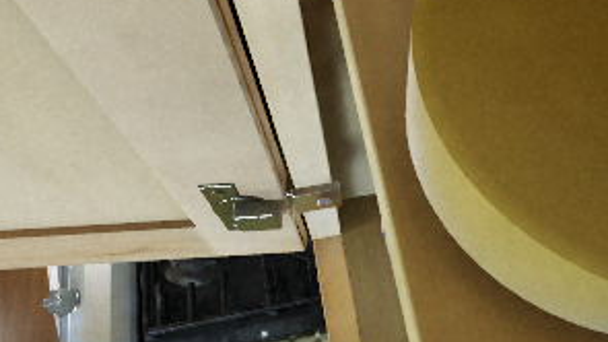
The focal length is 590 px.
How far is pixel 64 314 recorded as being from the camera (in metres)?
0.906

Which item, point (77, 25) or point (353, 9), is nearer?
point (353, 9)

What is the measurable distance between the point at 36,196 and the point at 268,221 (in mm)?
118

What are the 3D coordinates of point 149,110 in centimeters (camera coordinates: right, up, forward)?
(-5.7, 2.3, 23.4)

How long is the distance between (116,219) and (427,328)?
0.268 metres

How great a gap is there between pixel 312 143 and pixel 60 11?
0.116 meters

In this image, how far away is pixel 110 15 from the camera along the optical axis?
186 millimetres

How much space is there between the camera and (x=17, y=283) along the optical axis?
6.370ft

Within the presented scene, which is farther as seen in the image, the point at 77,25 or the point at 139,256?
the point at 139,256

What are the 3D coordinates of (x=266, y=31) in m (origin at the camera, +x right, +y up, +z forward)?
(-0.011, 0.045, 0.195)

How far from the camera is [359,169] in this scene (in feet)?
1.167

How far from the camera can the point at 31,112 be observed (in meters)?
0.246

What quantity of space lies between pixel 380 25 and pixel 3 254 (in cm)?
32.1

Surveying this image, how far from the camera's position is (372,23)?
0.483 feet

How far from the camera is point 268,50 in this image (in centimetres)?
20.4

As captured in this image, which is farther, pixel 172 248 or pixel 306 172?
pixel 172 248

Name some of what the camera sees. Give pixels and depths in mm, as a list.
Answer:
- stove grate (271, 310): 841 mm

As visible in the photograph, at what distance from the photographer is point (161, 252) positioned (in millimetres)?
386
